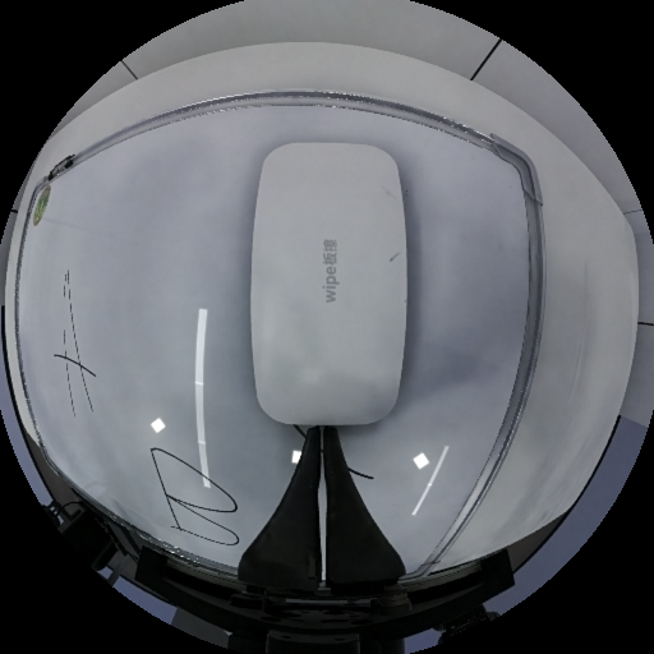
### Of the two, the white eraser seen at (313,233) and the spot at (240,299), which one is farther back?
Looks like the spot at (240,299).

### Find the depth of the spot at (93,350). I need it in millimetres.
Depth: 113 mm.

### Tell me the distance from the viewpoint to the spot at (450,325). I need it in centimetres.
It's about 11.5 cm away.

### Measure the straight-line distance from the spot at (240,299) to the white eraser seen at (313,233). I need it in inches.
I get 2.1 in.

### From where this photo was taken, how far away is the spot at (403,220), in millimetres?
I'd say 83 mm.

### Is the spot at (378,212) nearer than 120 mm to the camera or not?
yes

